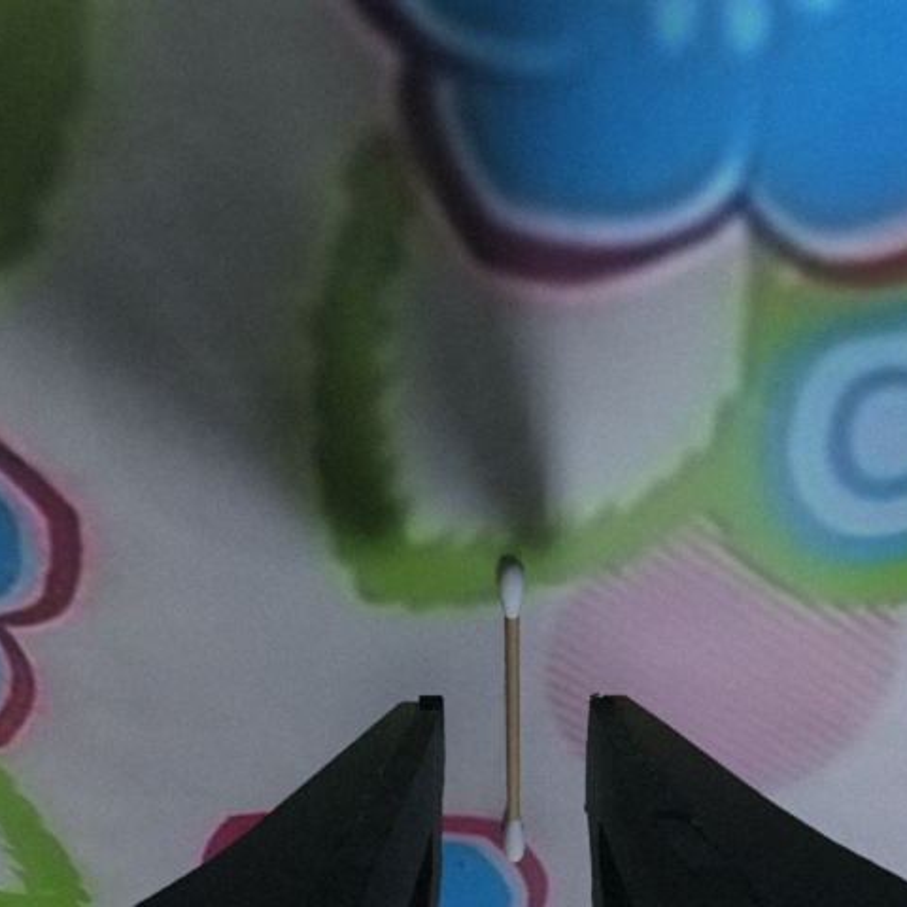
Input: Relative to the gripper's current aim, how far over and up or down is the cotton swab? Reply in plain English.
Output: To point right at the cotton swab, I need to shift 0.1 cm to the right and 4.4 cm down.
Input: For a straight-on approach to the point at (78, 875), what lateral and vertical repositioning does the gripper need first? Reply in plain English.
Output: Centering the claw on the point at (78, 875) means moving it 8.4 cm to the left and 5.9 cm down.
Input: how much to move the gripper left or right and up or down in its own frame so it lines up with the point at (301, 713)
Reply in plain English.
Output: To center the point at (301, 713) on the tool axis, the gripper moves 3.5 cm to the left and 1.6 cm down.
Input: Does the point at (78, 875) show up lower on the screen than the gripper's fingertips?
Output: Yes.
